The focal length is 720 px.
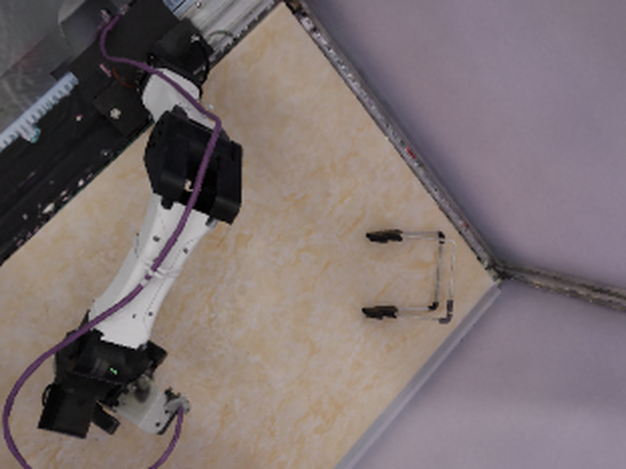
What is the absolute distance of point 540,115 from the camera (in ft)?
3.452

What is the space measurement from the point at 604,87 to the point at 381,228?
0.548 meters

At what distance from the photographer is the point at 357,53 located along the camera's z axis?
52.45 inches

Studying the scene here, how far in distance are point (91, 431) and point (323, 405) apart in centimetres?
42.3

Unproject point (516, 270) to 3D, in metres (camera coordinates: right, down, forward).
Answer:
(0.425, 0.076, 1.492)

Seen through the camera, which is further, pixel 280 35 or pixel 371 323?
pixel 371 323

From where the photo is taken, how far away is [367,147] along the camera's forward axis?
1332mm

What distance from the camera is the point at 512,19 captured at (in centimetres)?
93.8

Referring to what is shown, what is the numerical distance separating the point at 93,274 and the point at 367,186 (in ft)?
1.673

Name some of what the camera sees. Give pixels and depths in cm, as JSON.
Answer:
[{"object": "whiteboard stand", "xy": [385, 234], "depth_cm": 134.6}]

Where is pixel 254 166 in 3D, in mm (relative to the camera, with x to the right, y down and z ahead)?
(-99, -116, 1245)

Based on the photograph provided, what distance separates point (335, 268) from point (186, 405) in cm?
47.4

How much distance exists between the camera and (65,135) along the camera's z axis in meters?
1.102

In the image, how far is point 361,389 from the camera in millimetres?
1396

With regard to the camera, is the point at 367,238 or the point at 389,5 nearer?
the point at 389,5

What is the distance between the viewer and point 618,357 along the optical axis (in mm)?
1185

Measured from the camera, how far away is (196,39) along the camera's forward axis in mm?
1156

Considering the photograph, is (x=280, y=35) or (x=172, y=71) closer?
(x=172, y=71)
